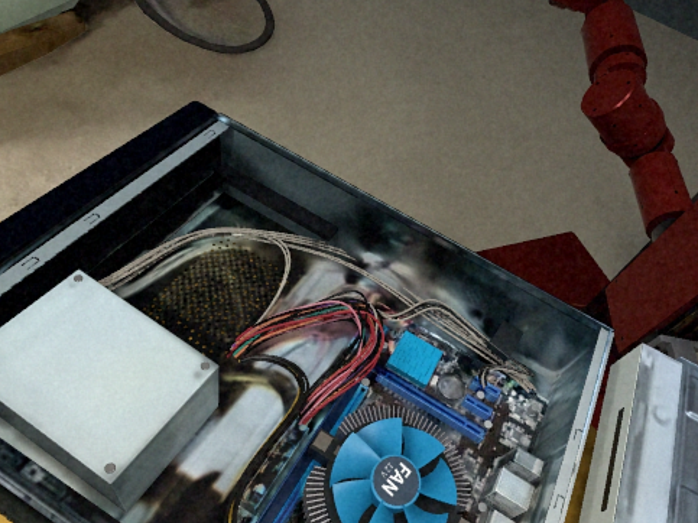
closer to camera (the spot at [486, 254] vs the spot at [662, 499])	the spot at [662, 499]
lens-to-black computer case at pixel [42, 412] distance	11.5 inches
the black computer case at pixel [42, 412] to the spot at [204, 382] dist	3.3 inches
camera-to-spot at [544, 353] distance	16.2 inches
